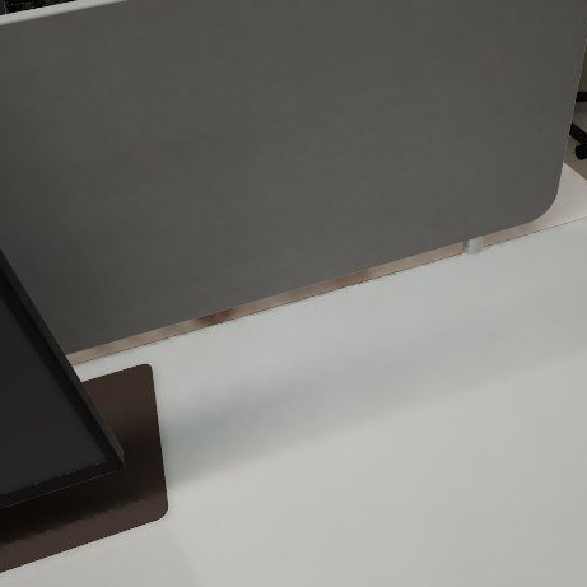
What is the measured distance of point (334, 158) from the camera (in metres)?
0.555

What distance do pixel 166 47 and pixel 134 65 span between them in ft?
0.092

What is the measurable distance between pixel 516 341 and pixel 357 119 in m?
0.270

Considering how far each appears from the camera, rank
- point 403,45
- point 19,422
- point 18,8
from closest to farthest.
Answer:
point 19,422 → point 403,45 → point 18,8

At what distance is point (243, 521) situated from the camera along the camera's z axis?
1.608 feet

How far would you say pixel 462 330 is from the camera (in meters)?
0.605

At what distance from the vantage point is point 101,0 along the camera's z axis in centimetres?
42.5

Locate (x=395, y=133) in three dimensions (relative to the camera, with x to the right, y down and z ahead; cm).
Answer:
(9.7, -15.2, 55.4)

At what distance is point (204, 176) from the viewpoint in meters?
0.532

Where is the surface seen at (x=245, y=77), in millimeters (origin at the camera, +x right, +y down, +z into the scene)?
(-39, -178, 483)

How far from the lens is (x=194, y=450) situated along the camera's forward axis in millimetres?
546

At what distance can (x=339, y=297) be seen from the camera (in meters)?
0.665

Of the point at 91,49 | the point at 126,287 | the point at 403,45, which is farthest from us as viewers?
the point at 126,287

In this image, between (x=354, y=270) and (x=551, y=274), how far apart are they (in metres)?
0.219

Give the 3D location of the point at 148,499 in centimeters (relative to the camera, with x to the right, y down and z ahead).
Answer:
(-12.3, 17.5, 51.4)

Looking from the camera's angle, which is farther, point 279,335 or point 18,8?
point 18,8

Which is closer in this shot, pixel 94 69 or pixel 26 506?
pixel 94 69

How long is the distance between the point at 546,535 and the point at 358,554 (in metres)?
0.144

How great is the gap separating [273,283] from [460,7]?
318 mm

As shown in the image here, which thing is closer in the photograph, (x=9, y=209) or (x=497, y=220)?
(x=9, y=209)

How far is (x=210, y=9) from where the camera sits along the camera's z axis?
0.443m

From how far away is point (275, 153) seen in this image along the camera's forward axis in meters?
0.535

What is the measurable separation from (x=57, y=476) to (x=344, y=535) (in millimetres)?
221
